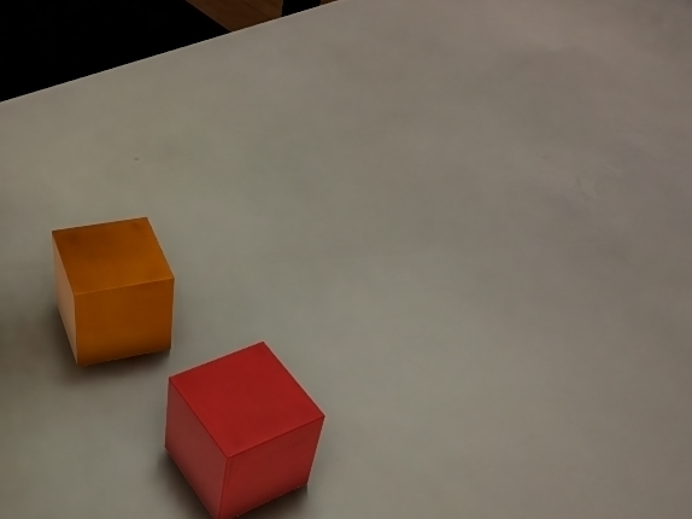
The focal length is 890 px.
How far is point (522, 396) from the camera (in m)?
0.373
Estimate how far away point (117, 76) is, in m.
0.521
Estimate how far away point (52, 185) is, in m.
0.445
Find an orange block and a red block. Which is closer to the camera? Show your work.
Orange block: at (107, 285), depth ≈ 33.9 cm
Red block: at (248, 450), depth ≈ 29.2 cm
Compare the depths: 29.2 < 33.9
Answer: red block
